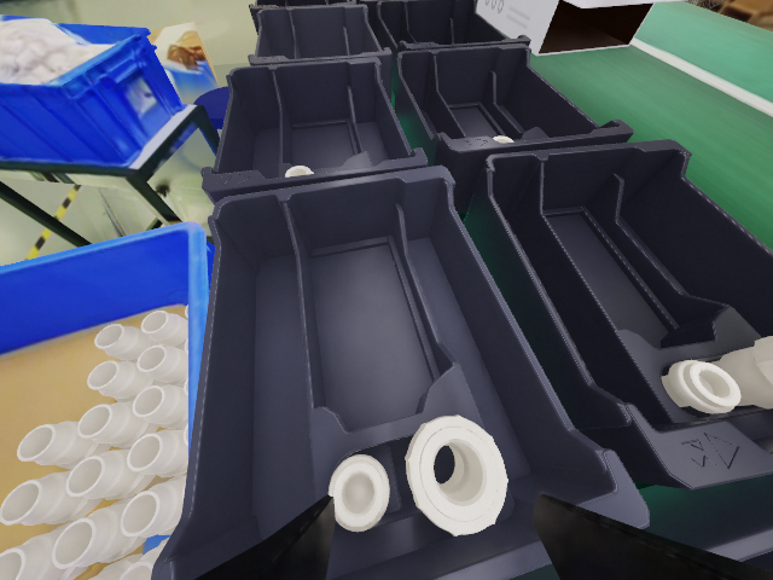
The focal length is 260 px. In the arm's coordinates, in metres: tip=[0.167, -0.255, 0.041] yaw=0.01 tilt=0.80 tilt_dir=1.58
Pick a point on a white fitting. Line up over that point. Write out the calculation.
White fitting: pixel (470, 448)
Going straight down, the gripper lands at: (423, 492)
Error right in the picture ≈ 0.023 m
Error up in the picture ≈ 0.016 m
Picture right, in the arm's axes = (cos(yaw), sin(yaw)) = (cos(0.01), sin(0.01)) = (1.000, 0.010)
Picture up, in the arm's axes = (-sin(yaw), cos(yaw)) = (-0.010, 1.000)
Move = error right * picture right + error up * picture up = 0.023 * (1.000, 0.010) + 0.016 * (-0.010, 1.000) = (0.023, 0.016) m
New position = tip + move = (0.167, -0.255) + (0.023, 0.016) = (0.190, -0.239) m
Length of the move = sqrt(0.023^2 + 0.016^2) = 0.028 m
Lined up before moving (within 0.02 m)? 0.028 >= 0.02, so no
